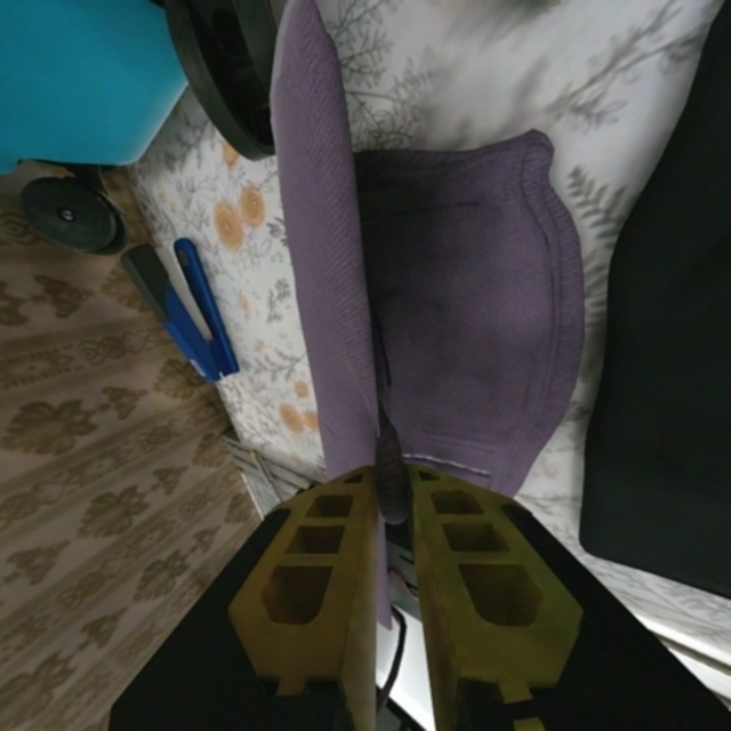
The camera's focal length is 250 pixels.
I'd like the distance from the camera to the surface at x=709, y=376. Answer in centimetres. 8.6 cm from the camera.
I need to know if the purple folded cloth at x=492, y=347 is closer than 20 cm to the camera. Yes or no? Yes.
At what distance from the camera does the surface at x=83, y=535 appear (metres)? Looks like 0.315 m.
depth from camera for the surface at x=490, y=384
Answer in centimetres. Its depth is about 13.8 cm.
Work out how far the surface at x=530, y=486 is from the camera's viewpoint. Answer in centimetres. Looks like 15.9 cm.
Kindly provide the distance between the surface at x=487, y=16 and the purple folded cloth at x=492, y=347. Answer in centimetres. It comes to 13.0 cm.
